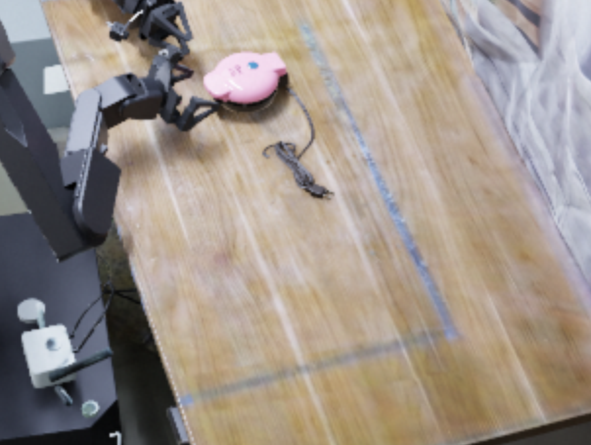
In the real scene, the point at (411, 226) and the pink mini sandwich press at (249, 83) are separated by 0.42 meters, point to point.
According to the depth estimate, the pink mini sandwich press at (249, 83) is 4.15 meters from the camera.
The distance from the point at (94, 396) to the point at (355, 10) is 0.93 meters.
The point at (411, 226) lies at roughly 4.00 meters from the camera.
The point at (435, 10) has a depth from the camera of 4.38 meters.
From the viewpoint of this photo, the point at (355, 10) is 4.38 meters away.
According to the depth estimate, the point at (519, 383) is 3.76 meters from the camera.
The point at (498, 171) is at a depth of 4.09 meters.
